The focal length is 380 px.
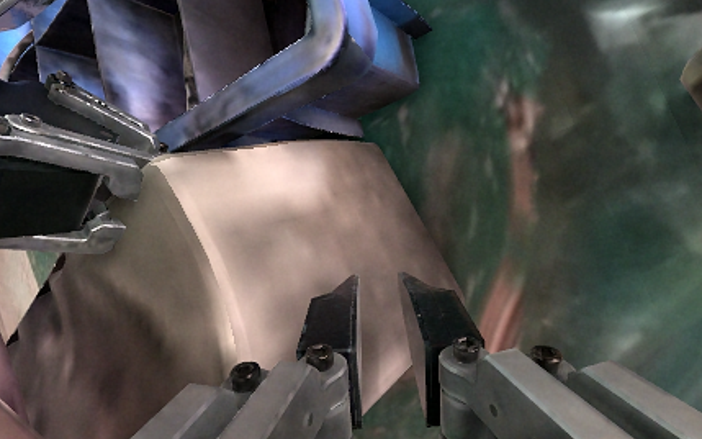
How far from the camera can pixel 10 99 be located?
0.14m

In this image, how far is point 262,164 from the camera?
0.16 metres

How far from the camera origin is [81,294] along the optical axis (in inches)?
6.04

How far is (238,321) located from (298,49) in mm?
101

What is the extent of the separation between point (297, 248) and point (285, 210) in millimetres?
17

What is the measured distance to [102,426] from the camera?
0.13 metres

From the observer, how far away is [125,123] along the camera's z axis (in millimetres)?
160

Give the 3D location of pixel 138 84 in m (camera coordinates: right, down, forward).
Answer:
(-0.164, -0.104, 0.304)

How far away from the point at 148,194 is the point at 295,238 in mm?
53

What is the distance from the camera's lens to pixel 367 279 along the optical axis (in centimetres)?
16.7

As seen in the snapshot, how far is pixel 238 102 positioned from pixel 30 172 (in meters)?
0.08

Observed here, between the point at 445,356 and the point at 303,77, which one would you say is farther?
the point at 303,77

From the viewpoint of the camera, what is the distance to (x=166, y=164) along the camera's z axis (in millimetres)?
133

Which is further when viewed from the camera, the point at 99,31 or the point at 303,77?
the point at 99,31

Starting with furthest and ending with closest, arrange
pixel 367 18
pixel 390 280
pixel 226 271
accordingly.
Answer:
pixel 390 280, pixel 367 18, pixel 226 271

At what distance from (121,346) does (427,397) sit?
0.371ft

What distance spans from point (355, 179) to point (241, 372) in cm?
14.6

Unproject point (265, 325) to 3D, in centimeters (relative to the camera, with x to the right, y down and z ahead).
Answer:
(-2.8, 3.5, 12.5)

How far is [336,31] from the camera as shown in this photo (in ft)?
0.45

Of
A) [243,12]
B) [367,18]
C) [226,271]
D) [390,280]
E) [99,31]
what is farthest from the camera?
[99,31]

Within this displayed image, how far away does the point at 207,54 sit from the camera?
0.756ft

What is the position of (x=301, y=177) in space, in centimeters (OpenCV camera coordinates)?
(-2.2, -1.8, 17.0)
